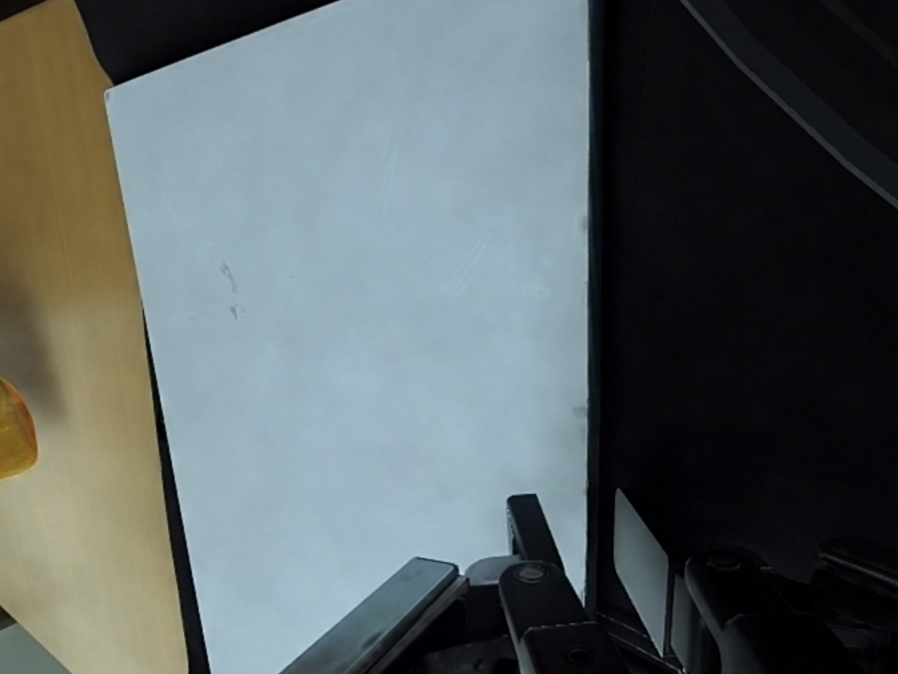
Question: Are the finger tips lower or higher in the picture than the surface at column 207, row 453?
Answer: lower

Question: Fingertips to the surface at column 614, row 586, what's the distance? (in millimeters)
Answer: 25

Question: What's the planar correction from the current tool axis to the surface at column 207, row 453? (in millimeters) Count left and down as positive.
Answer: (125, 23)

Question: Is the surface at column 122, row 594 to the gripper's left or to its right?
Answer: left

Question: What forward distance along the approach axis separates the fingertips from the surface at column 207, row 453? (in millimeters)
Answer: 114

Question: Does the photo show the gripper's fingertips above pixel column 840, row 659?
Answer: yes

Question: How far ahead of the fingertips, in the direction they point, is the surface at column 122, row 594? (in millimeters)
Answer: 240

